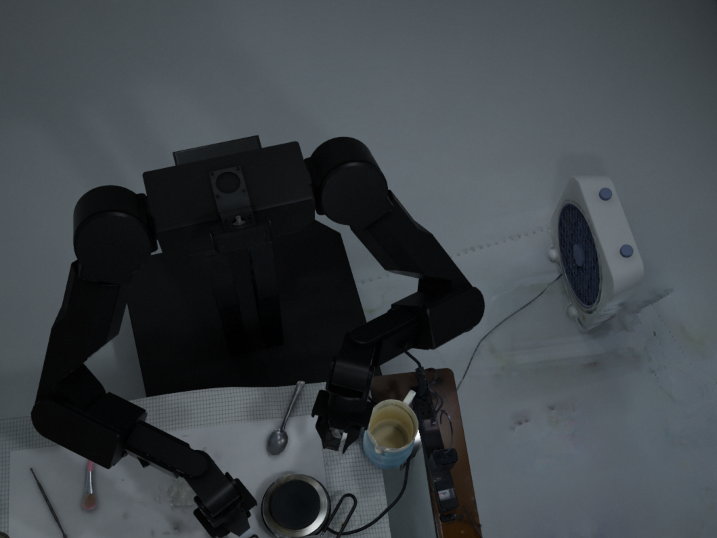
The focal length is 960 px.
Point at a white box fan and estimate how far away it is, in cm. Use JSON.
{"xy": [578, 254], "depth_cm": 282.6}
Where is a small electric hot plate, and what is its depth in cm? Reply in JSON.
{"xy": [296, 494], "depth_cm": 190.0}
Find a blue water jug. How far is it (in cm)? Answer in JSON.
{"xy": [389, 423], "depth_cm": 203.3}
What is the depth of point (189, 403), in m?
2.02
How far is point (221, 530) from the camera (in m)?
1.76
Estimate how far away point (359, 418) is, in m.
1.69
